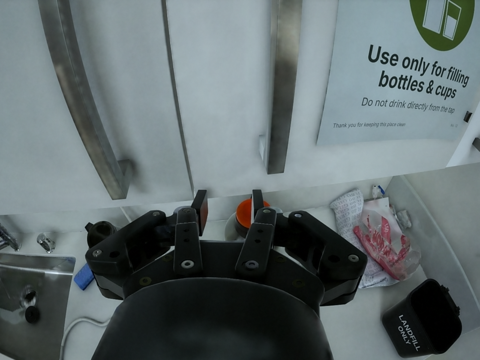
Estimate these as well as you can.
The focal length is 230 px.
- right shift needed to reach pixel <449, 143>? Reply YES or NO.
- YES
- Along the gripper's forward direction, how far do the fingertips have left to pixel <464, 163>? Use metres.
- approx. 0.071 meters
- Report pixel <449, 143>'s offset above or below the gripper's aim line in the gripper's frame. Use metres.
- up by 0.053 meters
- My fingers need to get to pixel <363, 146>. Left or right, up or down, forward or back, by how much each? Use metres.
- right by 0.124 meters, then up by 0.044 meters, then forward by 0.021 meters
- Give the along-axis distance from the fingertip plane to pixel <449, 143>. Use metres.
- approx. 0.041 meters
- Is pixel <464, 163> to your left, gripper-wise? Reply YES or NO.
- NO
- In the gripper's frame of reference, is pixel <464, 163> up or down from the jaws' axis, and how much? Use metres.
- up by 0.021 meters
